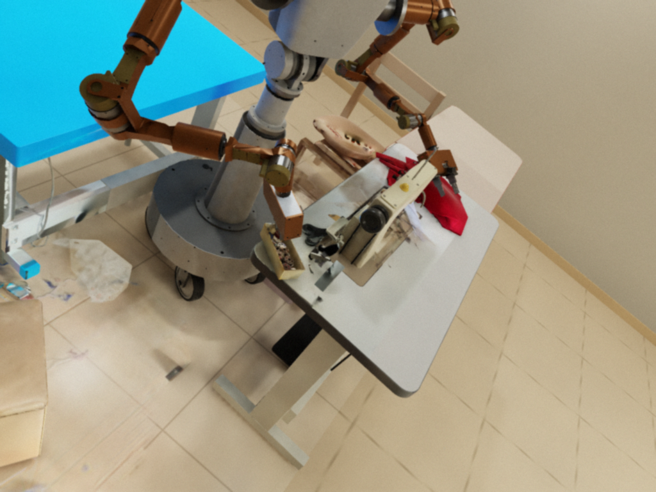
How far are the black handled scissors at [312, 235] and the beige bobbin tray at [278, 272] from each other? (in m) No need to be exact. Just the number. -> 0.2
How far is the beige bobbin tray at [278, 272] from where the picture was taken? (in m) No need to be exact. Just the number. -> 1.2
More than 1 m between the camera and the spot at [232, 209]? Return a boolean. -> True
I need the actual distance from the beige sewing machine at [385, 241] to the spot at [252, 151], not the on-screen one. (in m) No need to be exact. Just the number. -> 0.7
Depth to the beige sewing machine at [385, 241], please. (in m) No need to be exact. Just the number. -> 1.5
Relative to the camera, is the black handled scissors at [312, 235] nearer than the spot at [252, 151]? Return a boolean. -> False
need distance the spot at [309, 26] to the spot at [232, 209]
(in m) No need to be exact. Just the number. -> 0.8
